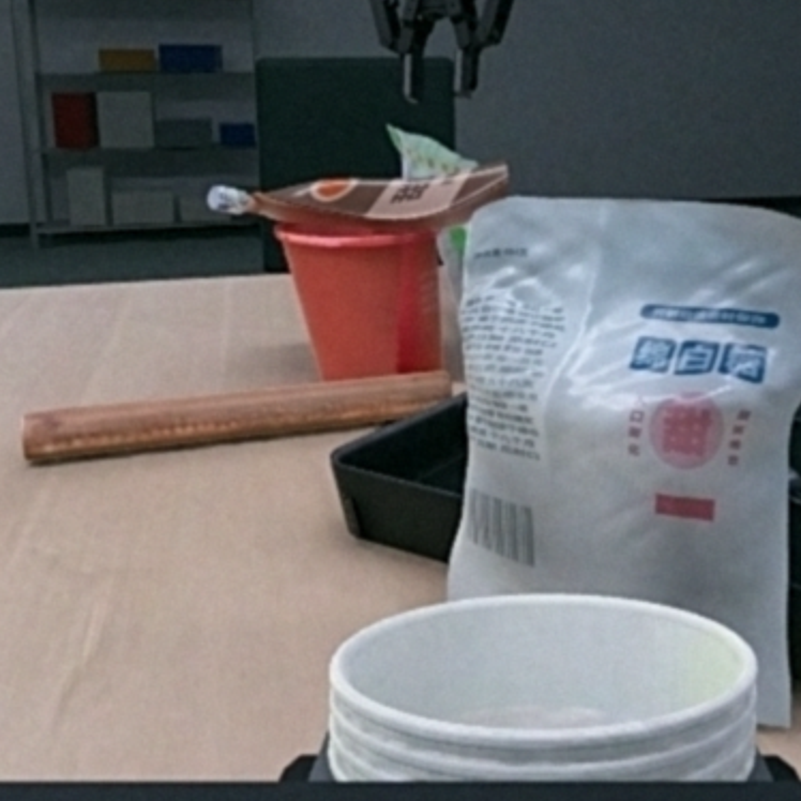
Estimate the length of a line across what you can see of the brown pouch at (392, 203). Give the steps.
Actual span ≈ 16.8 cm
Edge pixels: (270, 217), (507, 191)
Span in pixels = √((507 − 270)² + (217 − 191)²) = 238 px
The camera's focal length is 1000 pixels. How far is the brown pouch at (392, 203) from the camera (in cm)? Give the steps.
Depth = focal length × actual span ÷ span in pixels = 1000 × 16.8 ÷ 238 = 70.6 cm
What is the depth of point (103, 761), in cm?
31.4
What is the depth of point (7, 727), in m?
0.33
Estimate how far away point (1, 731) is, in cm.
32.8
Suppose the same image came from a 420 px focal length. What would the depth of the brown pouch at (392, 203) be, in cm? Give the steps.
Depth = focal length × actual span ÷ span in pixels = 420 × 16.8 ÷ 238 = 29.6 cm
